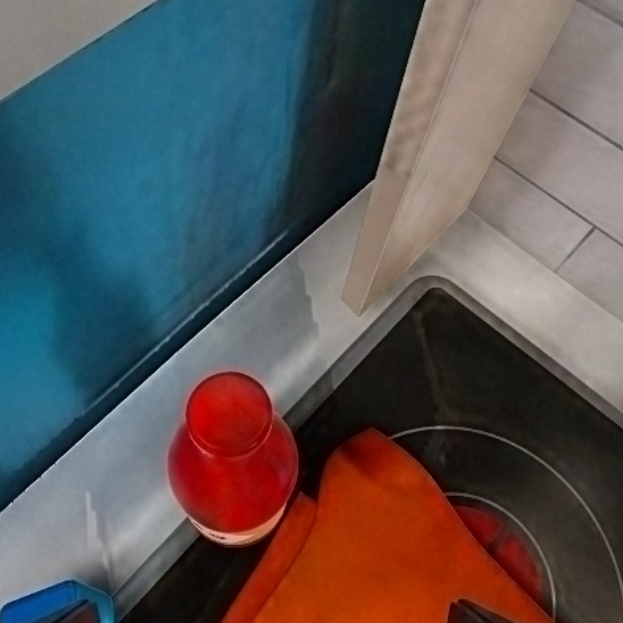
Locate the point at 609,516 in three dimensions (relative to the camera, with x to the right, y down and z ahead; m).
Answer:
(0.102, 0.070, 0.232)

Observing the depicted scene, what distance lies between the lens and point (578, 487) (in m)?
0.23

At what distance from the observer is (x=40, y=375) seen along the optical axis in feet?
0.63

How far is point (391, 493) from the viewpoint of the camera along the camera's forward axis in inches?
8.78

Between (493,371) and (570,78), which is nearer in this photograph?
(570,78)

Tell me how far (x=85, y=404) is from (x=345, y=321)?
0.10m

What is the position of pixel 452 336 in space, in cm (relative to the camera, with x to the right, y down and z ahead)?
(5.4, 0.9, 25.5)

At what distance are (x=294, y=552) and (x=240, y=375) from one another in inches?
4.00

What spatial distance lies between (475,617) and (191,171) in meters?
0.13

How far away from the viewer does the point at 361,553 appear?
0.696 feet

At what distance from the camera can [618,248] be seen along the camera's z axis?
0.800 ft

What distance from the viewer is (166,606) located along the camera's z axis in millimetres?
207

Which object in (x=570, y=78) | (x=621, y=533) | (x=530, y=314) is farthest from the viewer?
(x=530, y=314)

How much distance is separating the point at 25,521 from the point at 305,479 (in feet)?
0.31

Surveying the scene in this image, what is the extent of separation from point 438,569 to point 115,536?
0.346 feet

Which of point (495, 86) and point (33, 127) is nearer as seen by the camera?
point (33, 127)

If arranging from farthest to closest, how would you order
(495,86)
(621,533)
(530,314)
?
(530,314) > (621,533) > (495,86)

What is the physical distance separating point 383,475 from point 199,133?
12.9 centimetres

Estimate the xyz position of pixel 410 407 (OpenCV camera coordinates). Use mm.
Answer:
(36, 35, 242)

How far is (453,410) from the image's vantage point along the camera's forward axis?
24.3 centimetres

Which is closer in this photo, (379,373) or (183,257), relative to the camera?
(183,257)

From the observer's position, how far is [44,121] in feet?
0.41

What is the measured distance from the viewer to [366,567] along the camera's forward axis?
0.21 m
